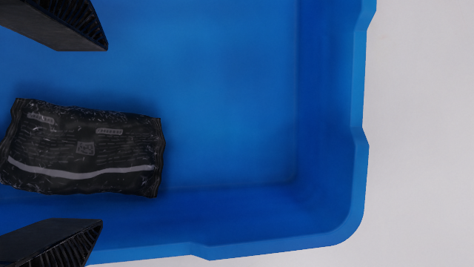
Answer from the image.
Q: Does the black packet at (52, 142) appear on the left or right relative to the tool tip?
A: Left
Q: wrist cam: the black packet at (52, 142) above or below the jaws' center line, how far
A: 0.3 cm down
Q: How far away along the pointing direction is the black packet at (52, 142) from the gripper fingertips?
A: 7.3 cm
